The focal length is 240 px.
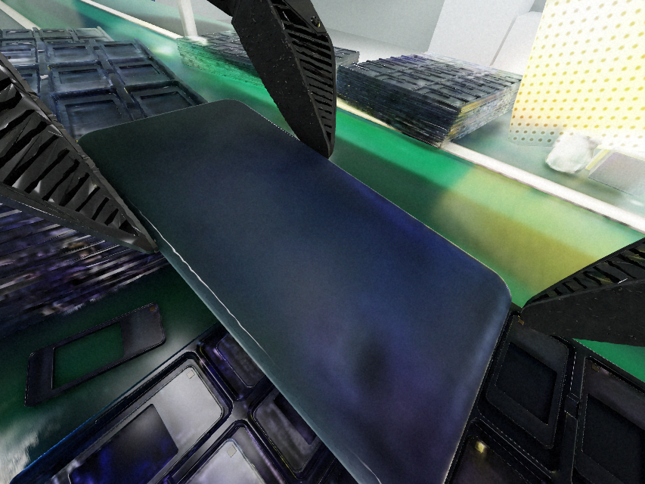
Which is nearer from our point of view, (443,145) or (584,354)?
(584,354)

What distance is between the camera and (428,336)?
70 millimetres

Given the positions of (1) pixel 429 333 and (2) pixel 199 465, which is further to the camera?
(2) pixel 199 465

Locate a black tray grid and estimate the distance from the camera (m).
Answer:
[265,453], 0.174 m

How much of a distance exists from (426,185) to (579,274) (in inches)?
17.47

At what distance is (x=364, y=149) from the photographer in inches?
22.33

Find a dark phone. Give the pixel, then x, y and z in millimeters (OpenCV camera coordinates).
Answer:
[367,337], at (12, 26, 66)

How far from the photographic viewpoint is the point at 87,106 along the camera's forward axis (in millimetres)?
250

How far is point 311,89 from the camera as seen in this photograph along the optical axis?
10.4cm

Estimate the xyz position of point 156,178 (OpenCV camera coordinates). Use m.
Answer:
(-0.060, -0.023, 0.086)

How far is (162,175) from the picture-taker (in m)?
0.087

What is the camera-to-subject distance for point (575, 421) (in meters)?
0.206

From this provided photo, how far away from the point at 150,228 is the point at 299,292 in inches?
1.99

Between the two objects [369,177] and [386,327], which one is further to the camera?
[369,177]

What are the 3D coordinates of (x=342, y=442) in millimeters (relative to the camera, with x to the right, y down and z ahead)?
(4, 42, 52)

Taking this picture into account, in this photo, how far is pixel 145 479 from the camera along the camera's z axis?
0.521 ft

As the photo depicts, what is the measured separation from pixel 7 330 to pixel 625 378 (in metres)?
0.589

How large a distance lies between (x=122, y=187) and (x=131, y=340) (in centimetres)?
22.9

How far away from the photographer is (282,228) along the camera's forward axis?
0.272ft
